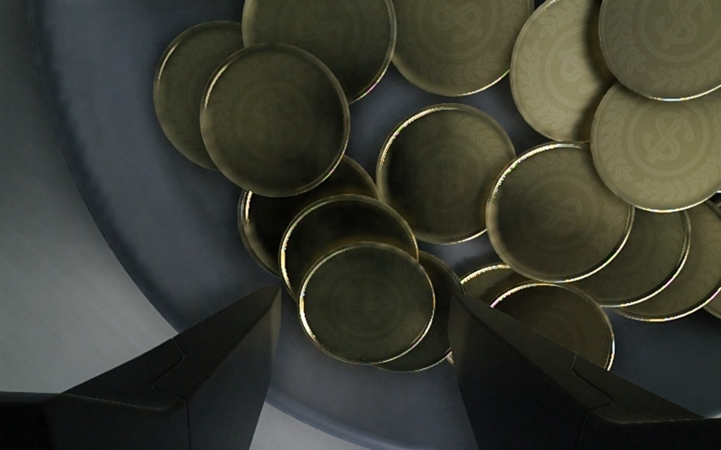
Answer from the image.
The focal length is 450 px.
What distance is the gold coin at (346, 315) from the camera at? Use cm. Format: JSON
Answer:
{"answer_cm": 11.1}
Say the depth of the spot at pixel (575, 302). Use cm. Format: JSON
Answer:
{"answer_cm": 11.0}
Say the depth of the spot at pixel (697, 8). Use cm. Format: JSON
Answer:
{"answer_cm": 9.3}
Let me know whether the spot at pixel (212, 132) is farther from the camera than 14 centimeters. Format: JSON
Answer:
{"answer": false}
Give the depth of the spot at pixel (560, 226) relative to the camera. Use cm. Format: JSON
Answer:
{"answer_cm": 10.6}
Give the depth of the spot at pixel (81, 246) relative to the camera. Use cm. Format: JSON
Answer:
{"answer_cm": 11.7}
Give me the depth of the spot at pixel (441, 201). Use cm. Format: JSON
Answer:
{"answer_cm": 10.9}
